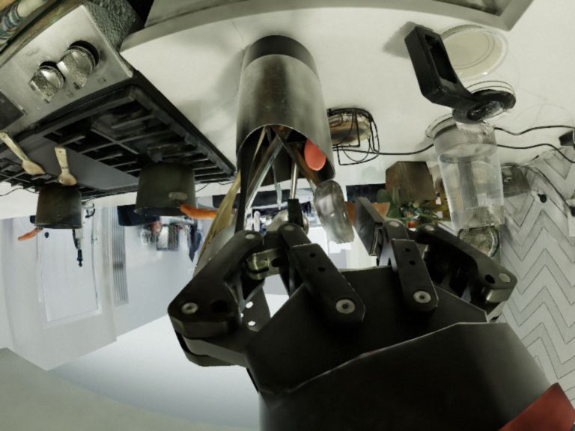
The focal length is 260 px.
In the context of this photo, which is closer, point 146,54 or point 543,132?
point 146,54

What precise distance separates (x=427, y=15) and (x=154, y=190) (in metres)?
0.61

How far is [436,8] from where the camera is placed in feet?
0.68

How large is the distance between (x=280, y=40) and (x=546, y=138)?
2.698 ft

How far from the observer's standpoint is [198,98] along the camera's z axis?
38.7cm

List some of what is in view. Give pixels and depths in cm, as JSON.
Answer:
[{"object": "glass kettle", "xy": [478, 173], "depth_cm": 43.2}, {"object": "glass carafe", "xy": [480, 76], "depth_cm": 20.8}, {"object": "potted plant", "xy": [415, 182], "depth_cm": 77.0}, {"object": "light wooden spatula", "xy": [4, 136], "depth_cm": 27.3}, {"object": "dark grey pot", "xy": [168, 188], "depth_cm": 57.0}, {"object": "cast iron grate", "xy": [151, 106], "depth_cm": 35.3}]

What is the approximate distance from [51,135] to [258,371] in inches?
23.02

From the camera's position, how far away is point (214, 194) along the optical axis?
45.13 inches

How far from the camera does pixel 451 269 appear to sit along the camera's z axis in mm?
105

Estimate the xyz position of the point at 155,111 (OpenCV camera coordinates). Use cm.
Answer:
(-21.2, -16.8, 36.6)

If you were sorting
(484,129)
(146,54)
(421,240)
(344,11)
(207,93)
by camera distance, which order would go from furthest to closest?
(484,129) > (207,93) > (146,54) > (344,11) > (421,240)

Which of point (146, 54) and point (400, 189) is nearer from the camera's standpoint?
point (146, 54)

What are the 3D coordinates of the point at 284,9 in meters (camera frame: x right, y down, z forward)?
(-0.004, -0.221, 0.223)

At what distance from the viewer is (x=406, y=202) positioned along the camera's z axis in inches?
30.83

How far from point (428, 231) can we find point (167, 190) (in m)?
0.57

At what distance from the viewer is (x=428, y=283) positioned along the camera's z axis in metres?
0.08

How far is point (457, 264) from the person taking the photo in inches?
3.99

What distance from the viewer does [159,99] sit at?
0.36 metres
